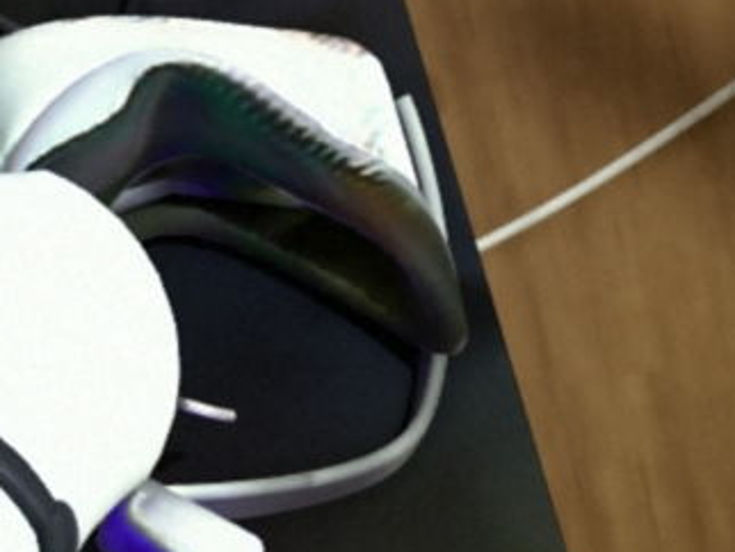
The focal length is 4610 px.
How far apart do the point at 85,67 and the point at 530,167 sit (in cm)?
108.8

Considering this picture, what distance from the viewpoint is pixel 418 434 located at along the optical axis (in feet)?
5.548

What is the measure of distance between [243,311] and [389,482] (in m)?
0.087

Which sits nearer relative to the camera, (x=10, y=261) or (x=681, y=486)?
(x=10, y=261)

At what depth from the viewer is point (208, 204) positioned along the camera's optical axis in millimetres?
1723

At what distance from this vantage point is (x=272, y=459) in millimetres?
1707

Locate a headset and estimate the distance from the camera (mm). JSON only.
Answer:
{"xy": [231, 160], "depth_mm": 1662}

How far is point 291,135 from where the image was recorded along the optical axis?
167.1 cm

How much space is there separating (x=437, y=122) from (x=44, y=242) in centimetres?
51.5

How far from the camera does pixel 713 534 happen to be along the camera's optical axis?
2.644m

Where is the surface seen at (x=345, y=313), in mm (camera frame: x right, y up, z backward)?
(-8, -14, -1732)

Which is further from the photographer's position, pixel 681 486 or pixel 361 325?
pixel 681 486

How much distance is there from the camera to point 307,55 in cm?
169.3

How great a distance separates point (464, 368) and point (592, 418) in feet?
3.114

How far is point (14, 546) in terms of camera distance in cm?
119.7

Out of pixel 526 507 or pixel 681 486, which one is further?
pixel 681 486

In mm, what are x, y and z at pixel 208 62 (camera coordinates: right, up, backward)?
(-57, 77, -1665)

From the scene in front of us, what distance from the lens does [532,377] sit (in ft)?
8.783
